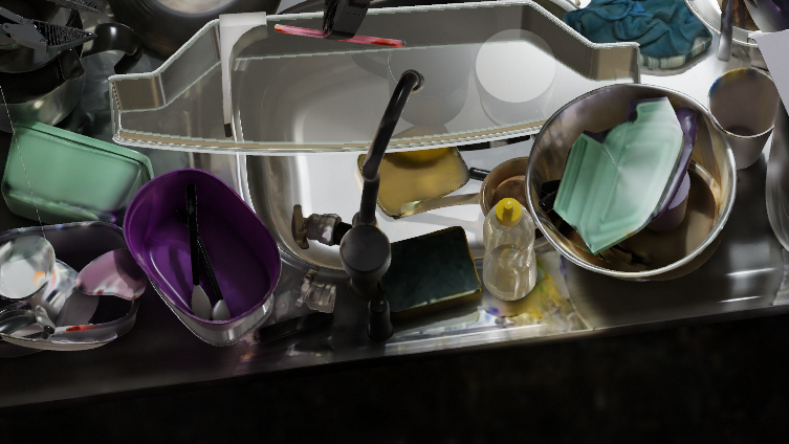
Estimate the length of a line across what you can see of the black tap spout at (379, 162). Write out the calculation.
True span ≈ 17.6 cm
Endpoints: (359, 216), (414, 70)
Span in pixels = √((414 − 359)² + (216 − 70)²) = 156 px
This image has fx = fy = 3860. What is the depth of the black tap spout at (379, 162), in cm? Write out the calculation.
Depth = focal length × true span / span in pixels = 3860 × 17.6 / 156 = 435.5 cm
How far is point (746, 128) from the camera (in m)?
4.43
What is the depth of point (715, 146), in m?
4.34
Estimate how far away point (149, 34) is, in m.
4.45
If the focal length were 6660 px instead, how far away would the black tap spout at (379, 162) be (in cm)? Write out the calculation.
Depth = focal length × true span / span in pixels = 6660 × 17.6 / 156 = 751.4 cm
